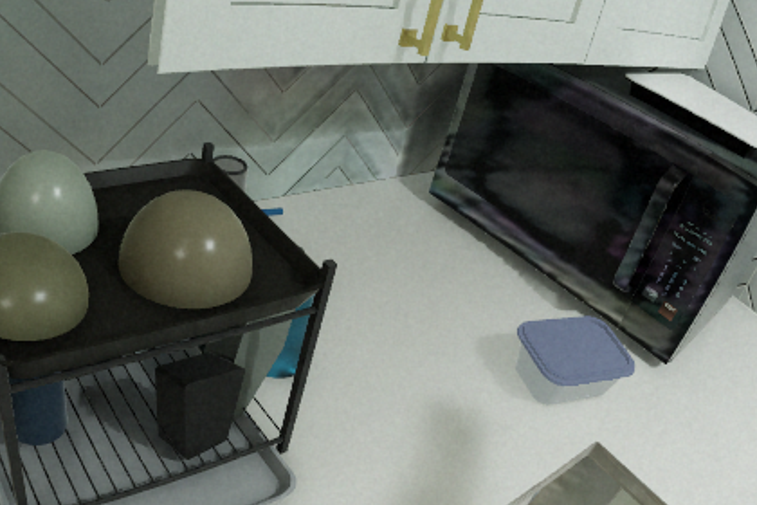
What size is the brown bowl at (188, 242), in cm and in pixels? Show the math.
Actual size ≈ 10.3 cm
Edge pixels: (120, 248), (250, 248)
Apparent size = 250 − 120 = 130 px
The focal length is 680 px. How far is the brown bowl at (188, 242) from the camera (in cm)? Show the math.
Distance from the camera = focal length × actual size ÷ apparent size = 680 × 10.3 ÷ 130 = 53.9 cm
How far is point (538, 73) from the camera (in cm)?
100.0
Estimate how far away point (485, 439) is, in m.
0.767
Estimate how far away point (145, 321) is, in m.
0.497
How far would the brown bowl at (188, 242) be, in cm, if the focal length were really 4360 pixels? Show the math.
Distance from the camera = focal length × actual size ÷ apparent size = 4360 × 10.3 ÷ 130 = 345.4 cm
